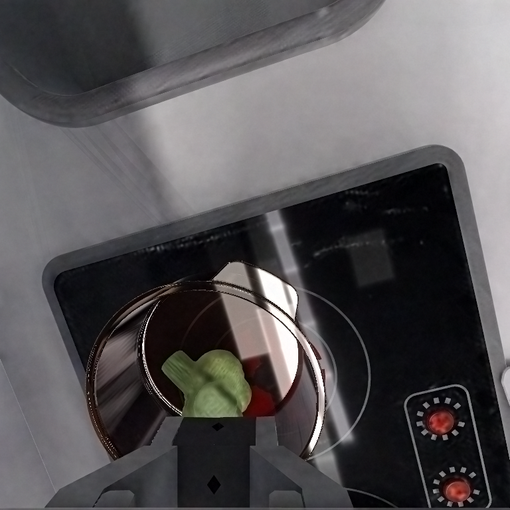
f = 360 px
<question>Pixel (x=362, y=4), left of the hand or right of it? Format: JSON</question>
<answer>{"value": "right"}</answer>
<question>To point directly at pixel (x=362, y=4), which way does the arm need to shift in the wrist camera view, upward or downward? Format: JSON</question>
<answer>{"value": "up"}</answer>
<question>Pixel (x=71, y=50) right of the gripper? Format: JSON</question>
<answer>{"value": false}</answer>
<question>Would the hand remain short of the green toy vegetable at (x=211, y=386) following a 0.09 m forward move along its axis? Format: JSON</question>
<answer>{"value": false}</answer>
<question>Does pixel (x=66, y=257) lie on the left-hand or right-hand side of the gripper? Format: JSON</question>
<answer>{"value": "left"}</answer>
<question>How far forward along the approach axis does pixel (x=362, y=4) sit relative to the gripper's fingertips (meters)? Format: JSON</question>
<answer>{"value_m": 0.040}</answer>
